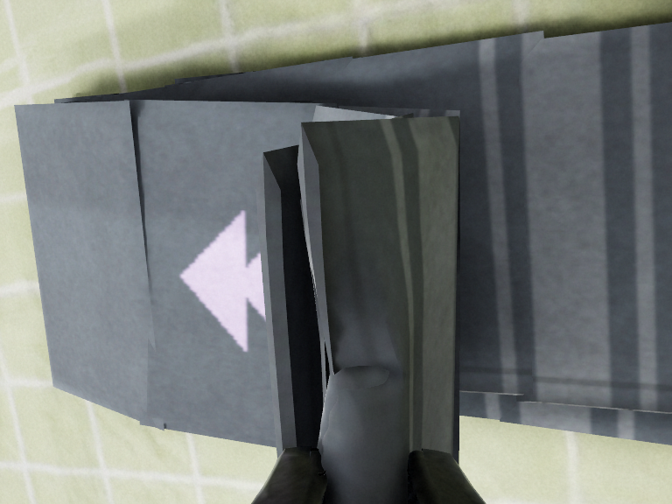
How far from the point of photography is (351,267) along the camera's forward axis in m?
0.115

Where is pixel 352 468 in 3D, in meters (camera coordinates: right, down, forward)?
(0.002, 0.028, 0.102)

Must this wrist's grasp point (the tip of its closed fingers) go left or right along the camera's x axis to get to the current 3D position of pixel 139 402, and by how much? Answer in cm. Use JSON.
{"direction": "left", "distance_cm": 6.9}

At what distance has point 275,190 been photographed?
0.117 metres

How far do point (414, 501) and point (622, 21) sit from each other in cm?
15.3

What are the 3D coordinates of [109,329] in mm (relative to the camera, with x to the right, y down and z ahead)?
(-75, 26, 259)

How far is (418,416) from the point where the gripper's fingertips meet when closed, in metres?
0.031

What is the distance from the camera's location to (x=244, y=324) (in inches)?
9.25

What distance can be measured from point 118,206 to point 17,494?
0.181 meters

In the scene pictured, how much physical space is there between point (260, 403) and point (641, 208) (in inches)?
4.86

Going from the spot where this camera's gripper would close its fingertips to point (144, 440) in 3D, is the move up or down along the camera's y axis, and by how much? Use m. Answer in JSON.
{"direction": "down", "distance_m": 0.038}

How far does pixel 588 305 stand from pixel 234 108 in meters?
0.113

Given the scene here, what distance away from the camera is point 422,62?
0.706 ft

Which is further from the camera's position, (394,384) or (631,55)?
(631,55)

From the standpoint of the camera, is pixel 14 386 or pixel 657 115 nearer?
pixel 657 115

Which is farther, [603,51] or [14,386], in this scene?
[14,386]

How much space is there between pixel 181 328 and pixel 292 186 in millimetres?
133

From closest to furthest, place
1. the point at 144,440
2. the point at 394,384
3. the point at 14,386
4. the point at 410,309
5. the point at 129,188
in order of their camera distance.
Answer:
the point at 394,384 < the point at 410,309 < the point at 129,188 < the point at 144,440 < the point at 14,386

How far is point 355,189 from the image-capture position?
118mm

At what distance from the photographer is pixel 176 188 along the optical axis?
233mm

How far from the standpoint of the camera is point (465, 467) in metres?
0.249

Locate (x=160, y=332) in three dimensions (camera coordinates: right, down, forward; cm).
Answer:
(-5.5, 2.6, 24.5)

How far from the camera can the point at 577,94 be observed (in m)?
0.198

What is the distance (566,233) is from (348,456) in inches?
4.86

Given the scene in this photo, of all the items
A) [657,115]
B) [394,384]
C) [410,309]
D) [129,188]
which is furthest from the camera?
[129,188]

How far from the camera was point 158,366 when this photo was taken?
24.8 cm

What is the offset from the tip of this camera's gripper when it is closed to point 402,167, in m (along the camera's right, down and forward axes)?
(0.007, -0.051, 0.018)
